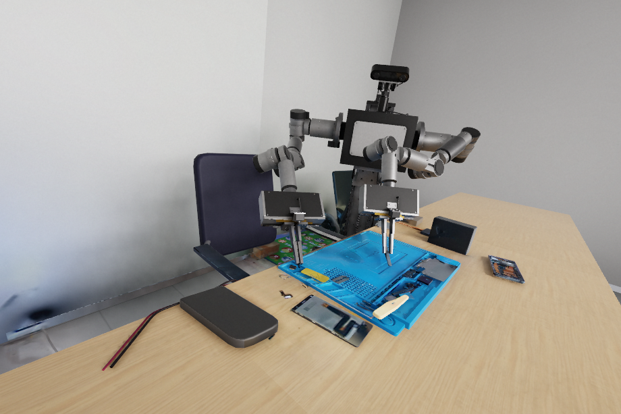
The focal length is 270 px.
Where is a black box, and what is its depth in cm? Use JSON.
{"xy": [441, 236], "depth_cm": 88.9}
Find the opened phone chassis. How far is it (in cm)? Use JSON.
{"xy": [507, 267], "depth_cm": 78.0}
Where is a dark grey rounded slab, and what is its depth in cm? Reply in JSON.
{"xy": [230, 316], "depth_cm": 43.0}
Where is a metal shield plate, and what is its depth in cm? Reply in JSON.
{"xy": [447, 269], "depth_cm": 69.5}
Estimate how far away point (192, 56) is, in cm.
145.9
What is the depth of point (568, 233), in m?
1.28
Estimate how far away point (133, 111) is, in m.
1.32
